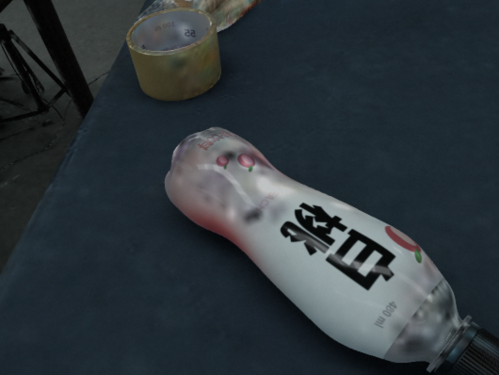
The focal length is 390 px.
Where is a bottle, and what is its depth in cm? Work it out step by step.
Location: (264, 215)
Edges: (172, 155), (456, 344)
Size in pixels = sqrt((456 - 172)^2 + (344 - 155)^2) = 341 px
Actual size: about 17.9 cm
Depth = focal length * actual size / size in pixels = 390 * 17.9 / 341 = 20.5 cm
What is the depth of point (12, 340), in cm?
25.7
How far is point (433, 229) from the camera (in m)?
0.27
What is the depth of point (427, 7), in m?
0.45
